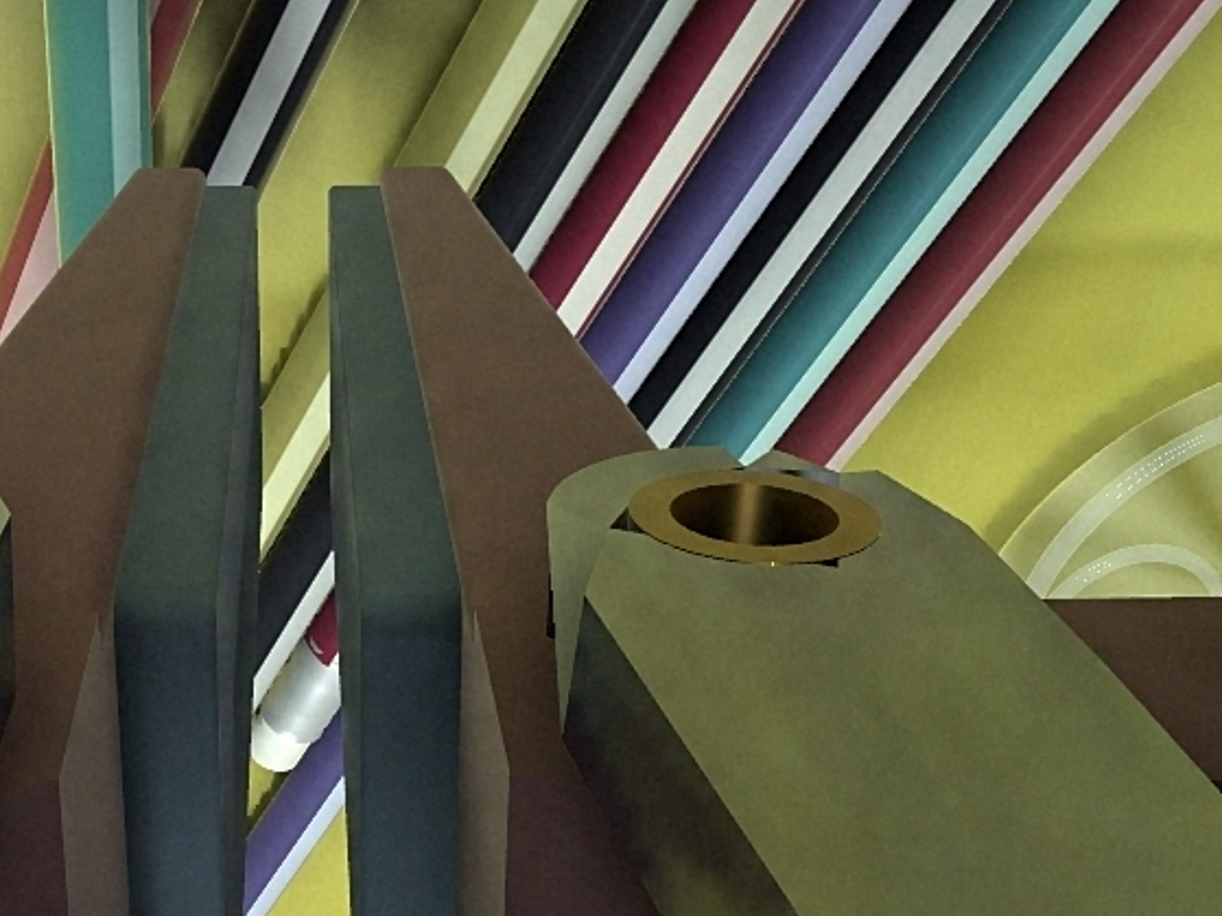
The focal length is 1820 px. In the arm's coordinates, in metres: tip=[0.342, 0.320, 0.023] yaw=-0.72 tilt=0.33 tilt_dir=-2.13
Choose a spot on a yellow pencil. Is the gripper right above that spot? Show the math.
Yellow pencil: at (525, 47)
Spot straight below the gripper: (264, 55)
Offset right in the image ≈ 0.020 m
Offset up in the image ≈ 0.000 m
Image right, in the arm's axes = (cos(yaw), sin(yaw)) = (cos(-0.72), sin(-0.72)) = (0.752, -0.659)
Image up, in the arm's axes = (-sin(yaw), cos(yaw)) = (0.659, 0.752)
Move = offset right * image right + offset up * image up = 0.020 * (0.752, -0.659) + 0.000 * (0.659, 0.752) = (0.015, -0.013) m
Goal = tip + move = (0.342, 0.320) + (0.015, -0.013) = (0.357, 0.307) m
Distance to move = sqrt(0.015^2 + (-0.013)^2) = 0.01985 m
Lined up (within 0.02 m)? 0.01985 < 0.02, so yes
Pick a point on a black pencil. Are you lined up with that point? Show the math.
Black pencil: at (589, 101)
Spot straight below the gripper: (264, 55)
Offset right in the image ≈ 0.025 m
Offset up in the image ≈ -0.004 m
Image right, in the arm's axes = (cos(yaw), sin(yaw)) = (cos(-0.72), sin(-0.72)) = (0.752, -0.659)
Image up, in the arm's axes = (-sin(yaw), cos(yaw)) = (0.659, 0.752)
Move = offset right * image right + offset up * image up = 0.025 * (0.752, -0.659) + (-0.004) * (0.659, 0.752) = (0.016, -0.019) m
Goal = tip + move = (0.342, 0.320) + (0.016, -0.019) = (0.358, 0.301) m
Distance to move = sqrt(0.016^2 + (-0.019)^2) = 0.025 m
Lined up (within 0.02 m)? 0.025 >= 0.02, so no
